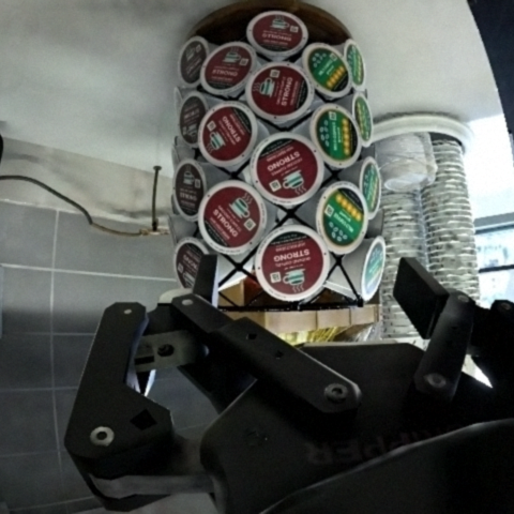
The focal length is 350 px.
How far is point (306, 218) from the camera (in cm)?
24.5
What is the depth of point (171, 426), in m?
0.067
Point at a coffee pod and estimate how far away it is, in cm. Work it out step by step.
Position in the image: (297, 248)
Endpoints: (292, 224), (292, 300)
Size in pixels = 300 - 224 = 76 px
Real size ≈ 5.0 cm
Distance = focal length * real size / size in pixels = 350 * 5.0 / 76 = 23.0 cm
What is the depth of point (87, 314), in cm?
56.2
